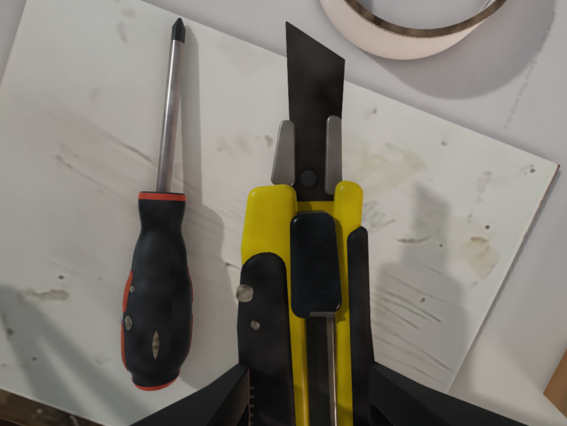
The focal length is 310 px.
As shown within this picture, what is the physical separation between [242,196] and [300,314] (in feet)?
0.235

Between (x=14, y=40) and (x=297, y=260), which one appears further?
(x=14, y=40)

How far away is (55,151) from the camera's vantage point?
0.143 metres

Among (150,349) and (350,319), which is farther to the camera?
(150,349)

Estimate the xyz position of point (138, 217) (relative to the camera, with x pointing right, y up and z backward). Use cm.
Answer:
(-6.9, -0.2, -14.5)

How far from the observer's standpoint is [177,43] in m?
0.131

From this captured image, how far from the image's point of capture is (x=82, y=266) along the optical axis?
14.8cm

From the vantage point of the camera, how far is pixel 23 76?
0.140m

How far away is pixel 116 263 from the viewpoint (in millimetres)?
148

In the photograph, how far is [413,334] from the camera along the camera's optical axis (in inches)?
5.87

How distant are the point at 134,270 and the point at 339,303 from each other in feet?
0.284

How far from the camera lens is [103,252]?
0.147m

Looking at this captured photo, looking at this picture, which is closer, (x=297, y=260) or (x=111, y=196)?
(x=297, y=260)

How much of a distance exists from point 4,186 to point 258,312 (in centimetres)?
14.3

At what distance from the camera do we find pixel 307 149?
0.090m

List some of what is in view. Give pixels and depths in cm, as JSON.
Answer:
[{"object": "white masking tape roll", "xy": [381, 38], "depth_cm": 12.5}]

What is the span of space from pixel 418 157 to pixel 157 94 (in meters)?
0.123

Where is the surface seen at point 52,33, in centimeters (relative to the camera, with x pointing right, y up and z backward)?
(-10.4, 8.1, -13.8)
